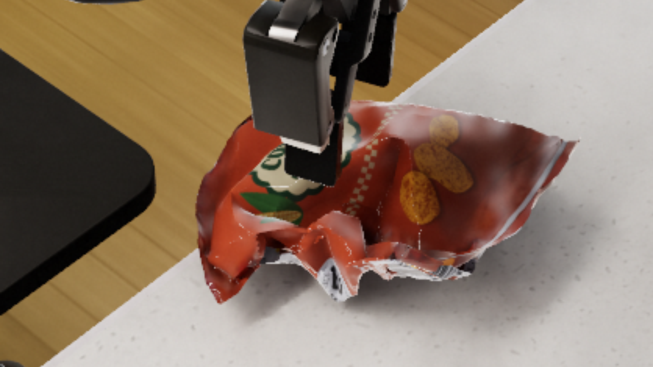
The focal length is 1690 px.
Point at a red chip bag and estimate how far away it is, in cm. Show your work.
Position in the image: (469, 189)
Edges: (195, 203), (537, 198)
Size in pixels = sqrt((537 - 195)^2 + (203 - 198)^2) = 342 px
Actual size: about 14.2 cm
Distance = focal length * actual size / size in pixels = 1690 * 14.2 / 342 = 70.2 cm
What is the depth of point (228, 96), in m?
2.029
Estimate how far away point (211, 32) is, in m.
2.112
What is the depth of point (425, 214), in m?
0.670
